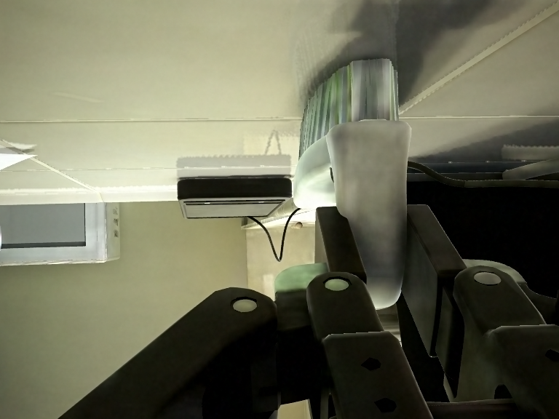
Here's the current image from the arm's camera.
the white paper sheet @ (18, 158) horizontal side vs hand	left
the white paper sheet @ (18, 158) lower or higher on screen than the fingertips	higher
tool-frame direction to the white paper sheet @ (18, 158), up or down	down
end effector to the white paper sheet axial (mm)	141
